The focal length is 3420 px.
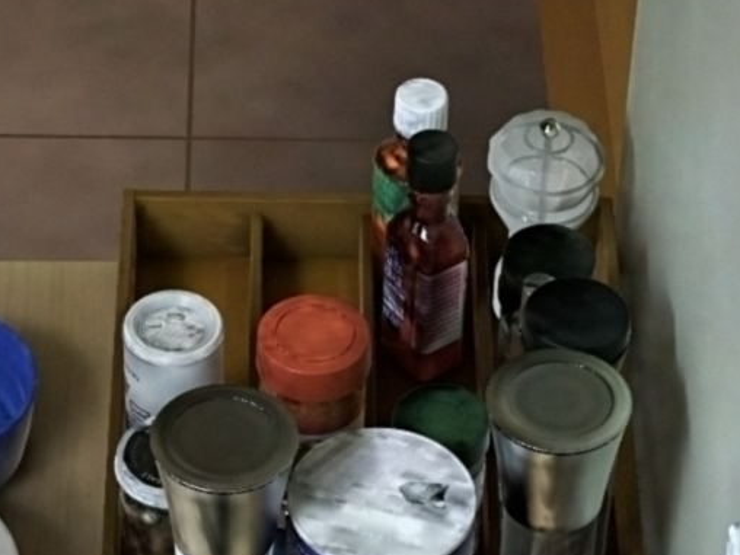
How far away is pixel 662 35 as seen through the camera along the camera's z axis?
1.67m

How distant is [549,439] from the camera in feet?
4.94

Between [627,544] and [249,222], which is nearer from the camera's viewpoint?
[627,544]

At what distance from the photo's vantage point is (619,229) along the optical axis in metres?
1.86

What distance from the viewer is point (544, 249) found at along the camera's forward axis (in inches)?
65.96

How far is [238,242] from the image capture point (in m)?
1.85

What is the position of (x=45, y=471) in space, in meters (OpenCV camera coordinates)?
(-0.166, 0.099, 1.753)

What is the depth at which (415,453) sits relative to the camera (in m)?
1.57

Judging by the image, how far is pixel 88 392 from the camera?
1794 mm

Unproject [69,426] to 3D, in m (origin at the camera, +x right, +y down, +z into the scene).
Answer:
(-0.156, 0.077, 1.776)

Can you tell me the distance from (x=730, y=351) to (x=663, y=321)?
23.1cm

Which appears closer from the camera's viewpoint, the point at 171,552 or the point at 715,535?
the point at 715,535

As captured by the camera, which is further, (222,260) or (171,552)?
(222,260)

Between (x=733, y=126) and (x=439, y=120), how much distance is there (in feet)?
1.10

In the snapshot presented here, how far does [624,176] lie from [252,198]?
0.655 feet

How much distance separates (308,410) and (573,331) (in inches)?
6.11

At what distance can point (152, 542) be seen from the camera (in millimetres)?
1644
